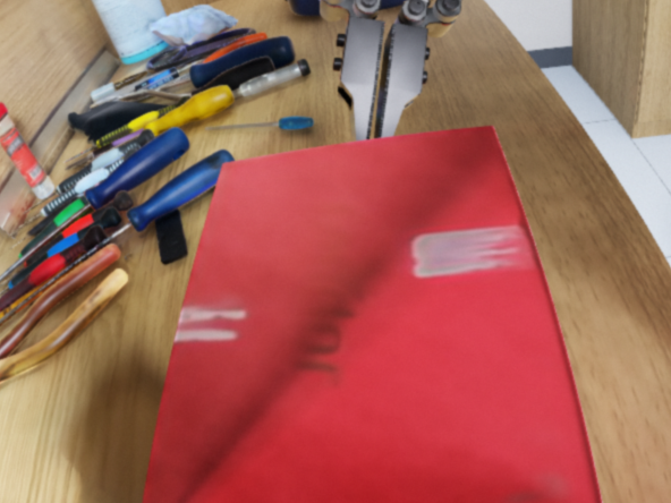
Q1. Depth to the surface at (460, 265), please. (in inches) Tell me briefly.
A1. Maybe 5.1 inches.

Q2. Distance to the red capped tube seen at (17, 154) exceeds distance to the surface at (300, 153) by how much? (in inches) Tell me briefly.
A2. That's about 8.2 inches.

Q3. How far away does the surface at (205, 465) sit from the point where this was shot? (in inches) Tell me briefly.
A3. Maybe 4.1 inches.

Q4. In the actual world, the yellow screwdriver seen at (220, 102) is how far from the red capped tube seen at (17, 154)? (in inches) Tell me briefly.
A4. 7.1 inches

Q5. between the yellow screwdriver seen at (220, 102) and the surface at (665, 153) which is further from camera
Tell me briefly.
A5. That's the surface at (665, 153).

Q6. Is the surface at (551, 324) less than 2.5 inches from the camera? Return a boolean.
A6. False

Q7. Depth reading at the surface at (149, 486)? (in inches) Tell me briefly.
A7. Roughly 4.1 inches.

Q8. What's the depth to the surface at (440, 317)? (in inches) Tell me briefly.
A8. It's about 4.7 inches away.

